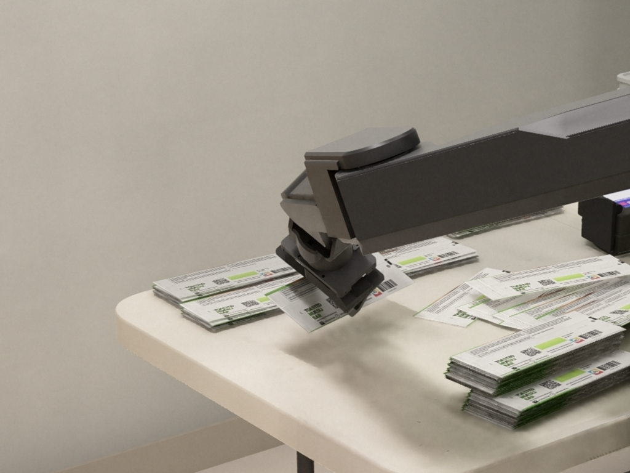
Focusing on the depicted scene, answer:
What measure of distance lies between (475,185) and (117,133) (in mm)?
1752

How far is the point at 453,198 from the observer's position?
1708mm

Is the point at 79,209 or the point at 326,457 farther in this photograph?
the point at 79,209

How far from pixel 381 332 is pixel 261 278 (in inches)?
8.86

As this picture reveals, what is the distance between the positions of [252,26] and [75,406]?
2.626ft

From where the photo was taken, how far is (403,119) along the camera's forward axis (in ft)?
12.286

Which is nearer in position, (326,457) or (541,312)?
(326,457)

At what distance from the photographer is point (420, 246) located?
2.561 meters

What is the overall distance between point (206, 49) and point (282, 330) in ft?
4.013

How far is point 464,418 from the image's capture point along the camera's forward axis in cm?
204.7

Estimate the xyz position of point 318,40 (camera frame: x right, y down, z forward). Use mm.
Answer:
(7, -384, 3570)

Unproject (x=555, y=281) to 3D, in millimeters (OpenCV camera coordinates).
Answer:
(316, 59, 2387)

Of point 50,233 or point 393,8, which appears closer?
point 50,233

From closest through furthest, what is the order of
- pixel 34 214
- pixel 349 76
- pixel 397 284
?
pixel 397 284 → pixel 34 214 → pixel 349 76

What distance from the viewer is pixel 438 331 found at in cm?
229.5

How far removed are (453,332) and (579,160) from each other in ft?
2.224

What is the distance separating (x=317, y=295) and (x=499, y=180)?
579mm

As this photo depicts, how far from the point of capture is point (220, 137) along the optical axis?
349.6 centimetres

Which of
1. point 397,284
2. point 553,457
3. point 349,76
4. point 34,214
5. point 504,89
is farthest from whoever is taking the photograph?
point 504,89

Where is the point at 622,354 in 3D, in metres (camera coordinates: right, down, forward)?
(0.363, 0.139, 2.140)

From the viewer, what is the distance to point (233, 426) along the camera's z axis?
368.4 centimetres

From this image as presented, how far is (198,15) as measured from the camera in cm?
339.7

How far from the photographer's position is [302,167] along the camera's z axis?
3.628 meters
